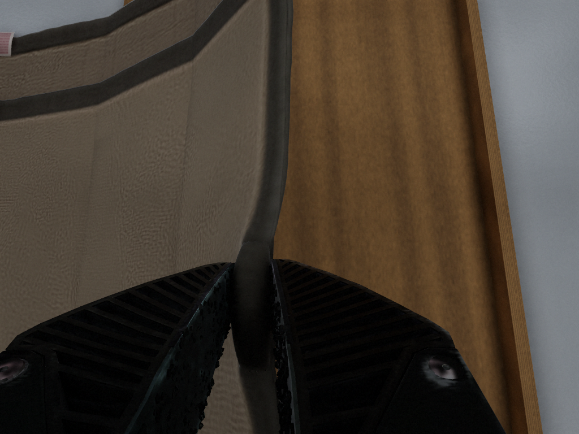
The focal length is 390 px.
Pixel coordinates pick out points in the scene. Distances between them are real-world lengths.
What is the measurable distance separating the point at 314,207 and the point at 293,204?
0.01 meters

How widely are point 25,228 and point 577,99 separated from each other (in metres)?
0.40

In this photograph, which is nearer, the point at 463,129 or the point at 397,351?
the point at 397,351

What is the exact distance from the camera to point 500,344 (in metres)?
0.24

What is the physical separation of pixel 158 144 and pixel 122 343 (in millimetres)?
172

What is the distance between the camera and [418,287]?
0.829ft

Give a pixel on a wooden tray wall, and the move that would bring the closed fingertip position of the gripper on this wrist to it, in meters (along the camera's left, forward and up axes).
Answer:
(513, 307), offset (-0.142, 0.123, -0.036)

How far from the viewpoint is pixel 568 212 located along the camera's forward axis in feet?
0.90

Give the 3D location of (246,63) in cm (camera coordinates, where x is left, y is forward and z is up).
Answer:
(1.9, 17.0, 6.6)

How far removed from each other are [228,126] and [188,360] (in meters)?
0.12

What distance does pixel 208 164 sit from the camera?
0.18m

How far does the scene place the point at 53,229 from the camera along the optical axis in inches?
9.84

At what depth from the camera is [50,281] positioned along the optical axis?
241 mm

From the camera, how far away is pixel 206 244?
165mm

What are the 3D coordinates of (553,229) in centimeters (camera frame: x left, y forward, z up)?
(-18.1, 27.0, -0.8)

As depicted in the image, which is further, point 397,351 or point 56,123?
point 56,123

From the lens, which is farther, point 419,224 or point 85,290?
point 419,224

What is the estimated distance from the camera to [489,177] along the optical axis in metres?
0.26
